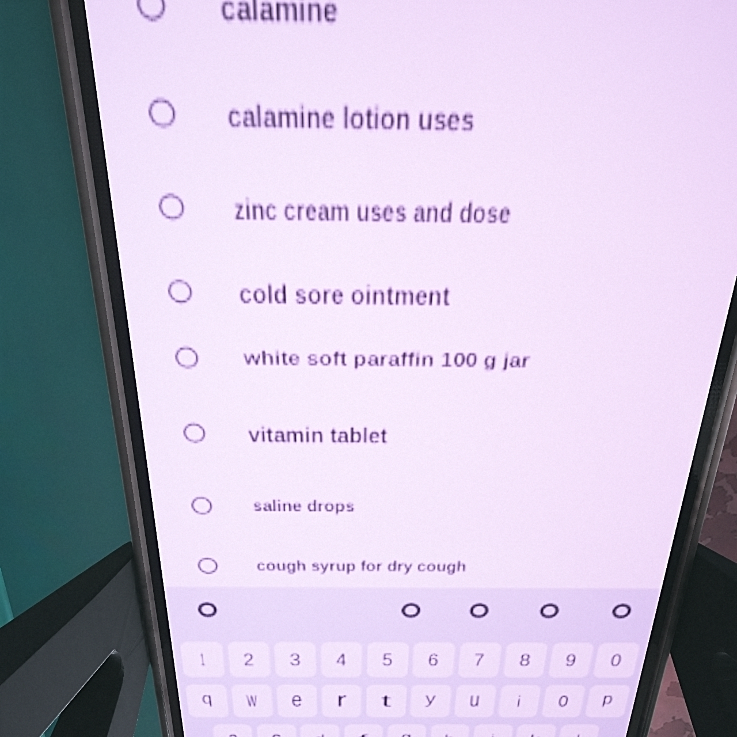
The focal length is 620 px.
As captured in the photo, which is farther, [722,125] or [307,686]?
[307,686]

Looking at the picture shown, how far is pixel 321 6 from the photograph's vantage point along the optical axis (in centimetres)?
6.0

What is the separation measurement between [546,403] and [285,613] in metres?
0.047

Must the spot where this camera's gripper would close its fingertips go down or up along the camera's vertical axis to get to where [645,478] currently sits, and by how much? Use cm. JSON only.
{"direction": "up", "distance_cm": 1.7}

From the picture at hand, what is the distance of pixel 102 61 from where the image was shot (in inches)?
2.43

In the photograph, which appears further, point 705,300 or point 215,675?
point 215,675

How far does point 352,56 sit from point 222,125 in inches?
0.58

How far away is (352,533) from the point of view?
0.273 ft

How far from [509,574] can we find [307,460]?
0.107ft

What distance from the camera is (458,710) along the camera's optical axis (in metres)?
0.096

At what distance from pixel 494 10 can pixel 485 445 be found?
0.048 m

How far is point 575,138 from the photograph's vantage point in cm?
6.5

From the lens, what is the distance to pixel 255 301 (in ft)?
0.233

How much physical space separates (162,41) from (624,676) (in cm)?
10.3

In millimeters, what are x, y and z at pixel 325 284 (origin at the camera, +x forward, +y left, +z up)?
(70, 5, 10)

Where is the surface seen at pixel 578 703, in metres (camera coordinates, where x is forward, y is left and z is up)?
(0.095, -0.032, -0.051)

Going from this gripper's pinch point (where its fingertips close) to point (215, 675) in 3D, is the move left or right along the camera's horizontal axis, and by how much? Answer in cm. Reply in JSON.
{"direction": "left", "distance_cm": 2.9}

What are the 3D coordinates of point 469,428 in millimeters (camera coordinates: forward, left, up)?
(77, -13, -7)

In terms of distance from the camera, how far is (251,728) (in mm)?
97

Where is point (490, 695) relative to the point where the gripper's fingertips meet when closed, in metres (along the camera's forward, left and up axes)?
(0.000, -0.012, -0.019)

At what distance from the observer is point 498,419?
77mm

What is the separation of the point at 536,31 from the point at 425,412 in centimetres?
4.2

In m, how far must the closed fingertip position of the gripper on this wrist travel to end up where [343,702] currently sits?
0.022

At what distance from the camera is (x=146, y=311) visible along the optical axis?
71 mm
